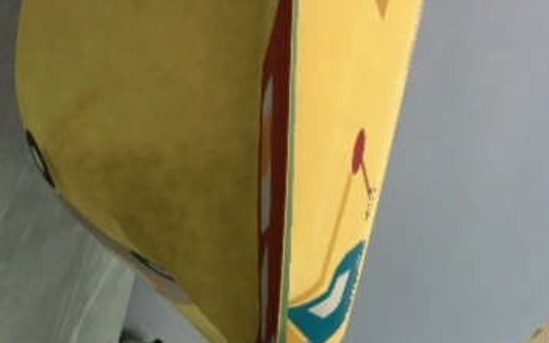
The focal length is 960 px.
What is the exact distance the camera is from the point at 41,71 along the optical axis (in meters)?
0.214

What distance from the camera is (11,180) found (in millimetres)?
357

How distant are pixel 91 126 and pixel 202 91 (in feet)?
0.124

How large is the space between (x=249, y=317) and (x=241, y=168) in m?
0.024

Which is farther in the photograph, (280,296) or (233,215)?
(233,215)

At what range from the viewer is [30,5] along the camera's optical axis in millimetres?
225

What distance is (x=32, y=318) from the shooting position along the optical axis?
0.426 meters

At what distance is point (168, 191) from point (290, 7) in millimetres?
50

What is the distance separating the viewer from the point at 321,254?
19.4cm

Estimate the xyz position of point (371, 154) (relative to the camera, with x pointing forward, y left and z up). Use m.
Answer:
(0.224, -0.023, 0.004)

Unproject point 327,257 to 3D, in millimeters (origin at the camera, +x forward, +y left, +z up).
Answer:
(204, -11, -18)

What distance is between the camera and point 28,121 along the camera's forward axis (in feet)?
0.746

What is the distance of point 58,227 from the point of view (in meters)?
0.428

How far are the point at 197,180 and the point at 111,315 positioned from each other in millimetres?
429

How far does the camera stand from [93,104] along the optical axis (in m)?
0.194

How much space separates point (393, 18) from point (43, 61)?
0.258ft

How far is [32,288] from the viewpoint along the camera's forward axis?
414mm

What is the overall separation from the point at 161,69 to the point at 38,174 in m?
0.219

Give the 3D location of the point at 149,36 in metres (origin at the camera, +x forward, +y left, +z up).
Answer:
(0.183, 0.024, 0.025)
